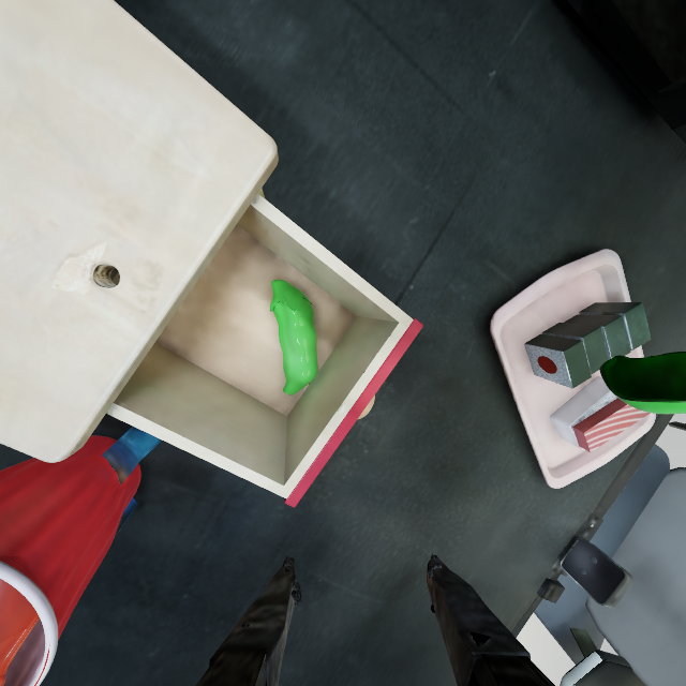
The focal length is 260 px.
how much farther the white block located at [601, 394] is than the point at [187, 139] (meters) = 0.169
measured depth of the green block located at [566, 362] (meters) = 0.222
the point at [15, 98] camera depth (meters) = 0.082
distance camera to the point at [256, 276] (meters) = 0.191
measured distance the green block located at [566, 362] to the white block located at [601, 394] (meters) = 0.086
the red block located at [602, 426] camera range (meters) = 0.245
